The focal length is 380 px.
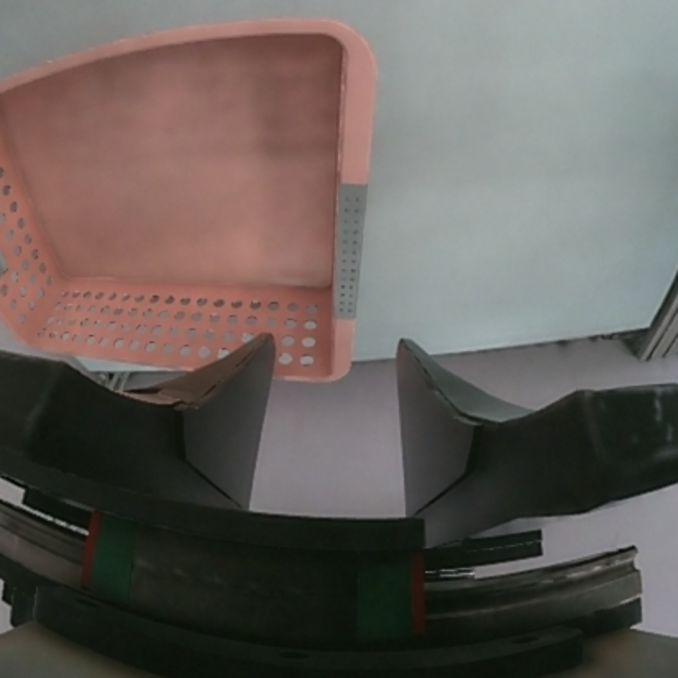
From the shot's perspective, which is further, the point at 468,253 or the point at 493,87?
the point at 468,253

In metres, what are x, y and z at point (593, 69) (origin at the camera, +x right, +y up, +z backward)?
(0.155, 0.160, -0.147)

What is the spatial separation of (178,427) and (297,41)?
19.7 cm

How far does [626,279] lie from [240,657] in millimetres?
379

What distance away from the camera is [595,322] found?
1.045 ft

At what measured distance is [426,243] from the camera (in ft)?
0.863

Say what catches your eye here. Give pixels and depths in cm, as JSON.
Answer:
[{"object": "pink plastic basket", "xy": [137, 163], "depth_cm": 21.3}]

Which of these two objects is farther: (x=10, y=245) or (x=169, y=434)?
(x=10, y=245)

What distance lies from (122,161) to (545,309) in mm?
370

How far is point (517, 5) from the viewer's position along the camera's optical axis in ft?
0.420

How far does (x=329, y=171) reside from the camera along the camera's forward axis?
0.718 ft

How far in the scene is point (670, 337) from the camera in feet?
1.082

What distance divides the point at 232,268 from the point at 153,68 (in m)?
0.163

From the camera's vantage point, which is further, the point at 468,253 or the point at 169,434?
the point at 468,253

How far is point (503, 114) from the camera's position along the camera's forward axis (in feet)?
0.597

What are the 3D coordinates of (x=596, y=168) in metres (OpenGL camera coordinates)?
(0.180, 0.116, -0.198)

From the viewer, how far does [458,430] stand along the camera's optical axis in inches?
2.67

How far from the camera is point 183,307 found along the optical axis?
0.281m
